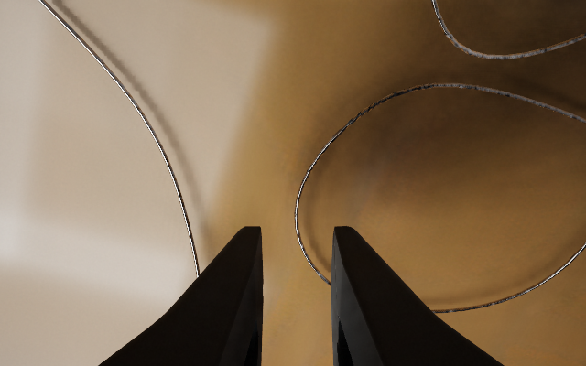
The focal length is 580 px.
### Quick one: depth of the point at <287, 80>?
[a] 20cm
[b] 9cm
b

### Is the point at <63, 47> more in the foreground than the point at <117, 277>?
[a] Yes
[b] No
a

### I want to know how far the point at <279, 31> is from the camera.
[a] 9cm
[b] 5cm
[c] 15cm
a

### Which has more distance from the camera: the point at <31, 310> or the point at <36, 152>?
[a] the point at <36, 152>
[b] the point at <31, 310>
b

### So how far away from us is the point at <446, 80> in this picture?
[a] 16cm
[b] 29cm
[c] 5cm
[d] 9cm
d

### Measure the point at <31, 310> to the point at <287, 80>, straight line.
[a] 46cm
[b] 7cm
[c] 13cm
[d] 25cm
b

